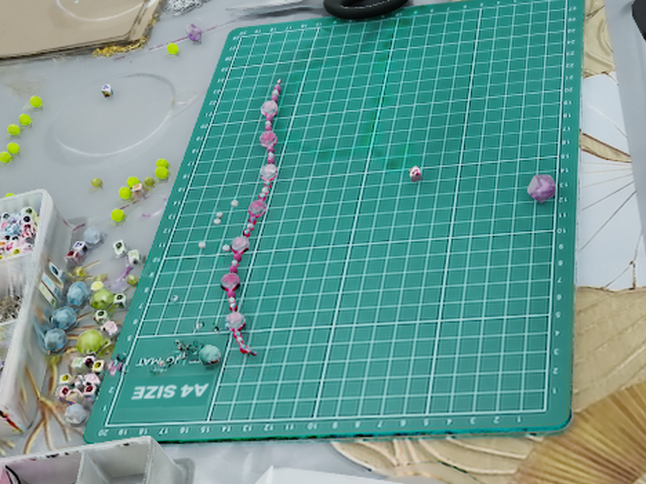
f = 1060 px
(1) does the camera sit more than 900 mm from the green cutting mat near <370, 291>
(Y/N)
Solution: N
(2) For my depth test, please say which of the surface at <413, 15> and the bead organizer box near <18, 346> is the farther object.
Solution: surface at <413, 15>
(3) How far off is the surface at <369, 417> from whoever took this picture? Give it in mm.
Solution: 445
